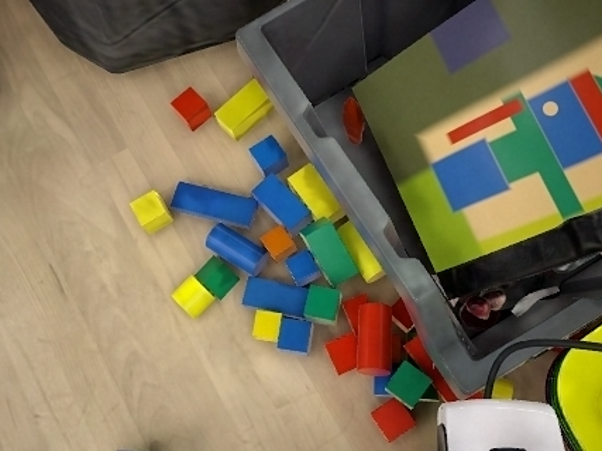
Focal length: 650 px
1. If I'm looking through this camera, how far away is the spot at (387, 268)? Measure in centimeters. No need to be exact. Format: JSON
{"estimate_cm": 49}
2. Of the spot at (556, 169) and the red cylinder block at pixel (370, 338), which is a longer way from the camera? Format: JSON
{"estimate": "red cylinder block at pixel (370, 338)"}
3. Checking: how far is the green block at pixel (224, 278) from my camera right now? Measure in centimeters. No need to be exact. Format: JSON
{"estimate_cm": 66}
